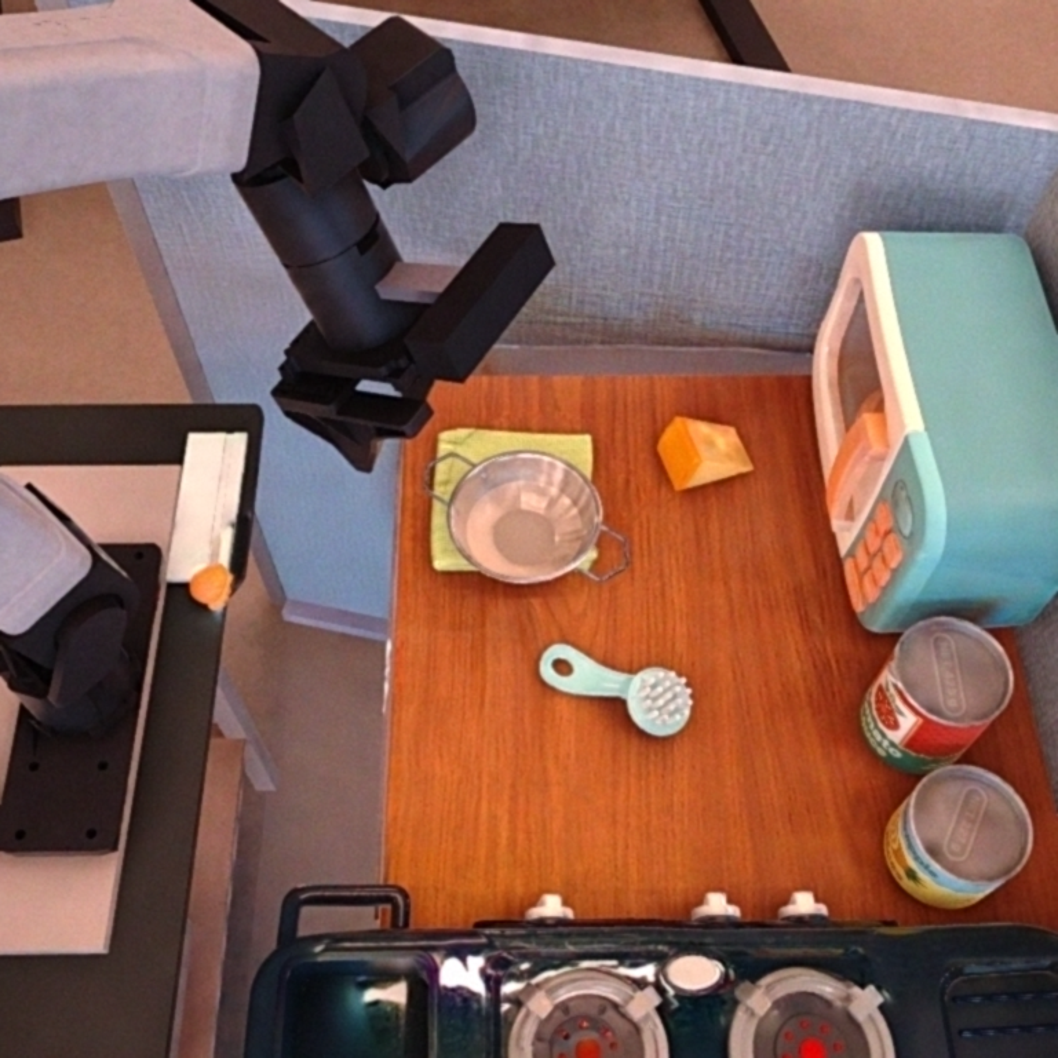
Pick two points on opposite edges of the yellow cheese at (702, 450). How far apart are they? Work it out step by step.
Actual size ≈ 4.3 cm
Edges: (694, 420), (711, 480)
Size in pixels = √((711 − 694)² + (480 − 420)²) = 62 px
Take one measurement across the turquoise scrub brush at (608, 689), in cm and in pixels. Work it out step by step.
Actual size ≈ 9.4 cm
Edges: (540, 672), (689, 709)
Size in pixels = √((689 − 540)² + (709 − 672)²) = 154 px
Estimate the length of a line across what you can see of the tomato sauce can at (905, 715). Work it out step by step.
Actual size ≈ 6.2 cm
Edges: (868, 691), (961, 753)
Size in pixels = √((961 − 868)² + (753 − 691)²) = 112 px
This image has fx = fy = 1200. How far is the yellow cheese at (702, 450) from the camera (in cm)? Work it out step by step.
Distance from the camera = focal length × actual size ÷ size in pixels = 1200 × 4.3 ÷ 62 = 83.2 cm
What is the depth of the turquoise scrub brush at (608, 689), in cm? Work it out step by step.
Distance from the camera = focal length × actual size ÷ size in pixels = 1200 × 9.4 ÷ 154 = 73.2 cm
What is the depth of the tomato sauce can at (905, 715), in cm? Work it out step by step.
Distance from the camera = focal length × actual size ÷ size in pixels = 1200 × 6.2 ÷ 112 = 66.4 cm
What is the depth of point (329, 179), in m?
0.546
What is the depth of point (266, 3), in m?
0.522
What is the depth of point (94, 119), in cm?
45.0
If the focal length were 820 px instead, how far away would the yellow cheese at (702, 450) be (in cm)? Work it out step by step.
Distance from the camera = focal length × actual size ÷ size in pixels = 820 × 4.3 ÷ 62 = 56.9 cm
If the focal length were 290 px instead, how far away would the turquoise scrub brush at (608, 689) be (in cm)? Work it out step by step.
Distance from the camera = focal length × actual size ÷ size in pixels = 290 × 9.4 ÷ 154 = 17.7 cm
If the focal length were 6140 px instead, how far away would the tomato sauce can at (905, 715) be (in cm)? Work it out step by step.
Distance from the camera = focal length × actual size ÷ size in pixels = 6140 × 6.2 ÷ 112 = 339.9 cm
